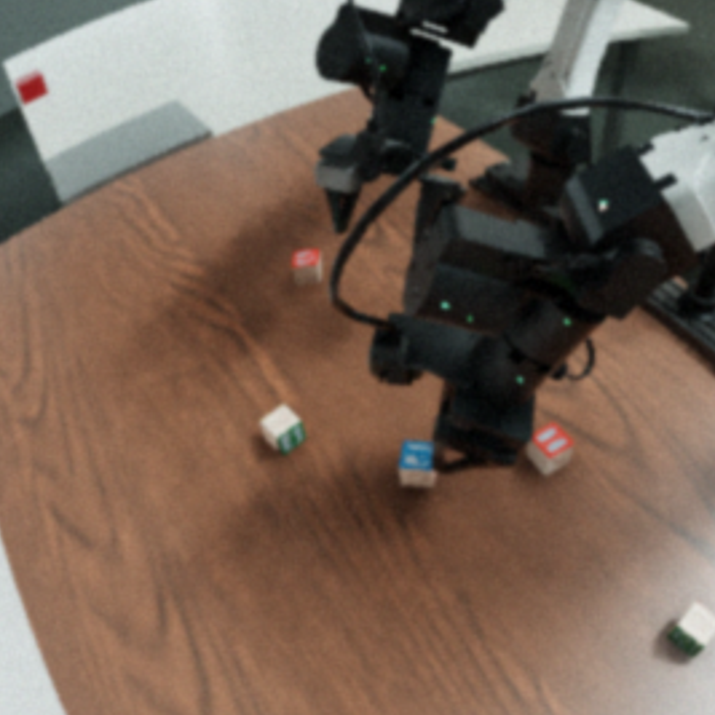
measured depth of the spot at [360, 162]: 22.1 inches.
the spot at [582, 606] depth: 19.9 inches.
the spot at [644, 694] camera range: 17.5 inches.
